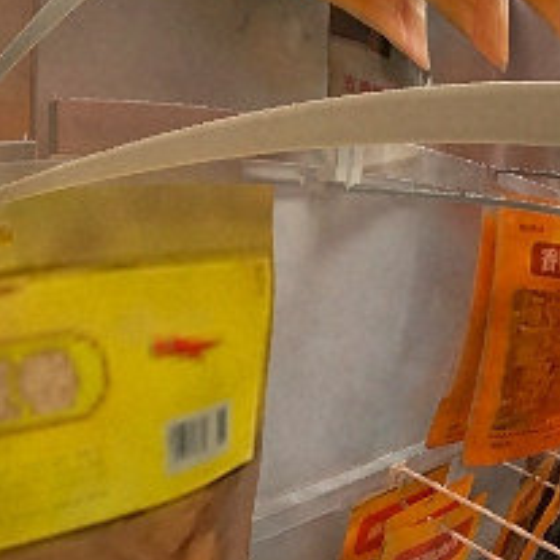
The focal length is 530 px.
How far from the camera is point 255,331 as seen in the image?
188 mm

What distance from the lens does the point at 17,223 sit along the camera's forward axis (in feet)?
0.44

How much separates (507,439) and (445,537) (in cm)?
10.8

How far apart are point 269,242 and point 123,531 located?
0.11 m

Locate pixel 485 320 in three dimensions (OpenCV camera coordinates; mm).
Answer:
(172, 26, 425)

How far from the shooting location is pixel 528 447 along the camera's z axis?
0.45 meters

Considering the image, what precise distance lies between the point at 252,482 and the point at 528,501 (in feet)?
1.57

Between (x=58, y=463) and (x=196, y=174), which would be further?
(x=196, y=174)

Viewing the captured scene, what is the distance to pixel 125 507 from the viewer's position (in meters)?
0.16

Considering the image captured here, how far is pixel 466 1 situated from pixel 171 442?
0.19 m

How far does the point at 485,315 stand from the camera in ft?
1.39

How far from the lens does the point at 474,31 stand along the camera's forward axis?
17.7cm

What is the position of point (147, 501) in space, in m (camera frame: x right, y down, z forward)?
(-0.044, 0.074, 0.163)

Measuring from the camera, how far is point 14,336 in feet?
0.43

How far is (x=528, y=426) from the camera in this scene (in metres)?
0.44

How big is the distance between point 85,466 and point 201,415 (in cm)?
4.4

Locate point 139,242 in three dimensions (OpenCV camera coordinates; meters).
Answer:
(-0.042, -0.012, 0.157)

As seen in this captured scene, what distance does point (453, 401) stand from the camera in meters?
0.44

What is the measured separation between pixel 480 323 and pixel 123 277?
1.124 ft

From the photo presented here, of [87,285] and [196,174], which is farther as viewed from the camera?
[196,174]
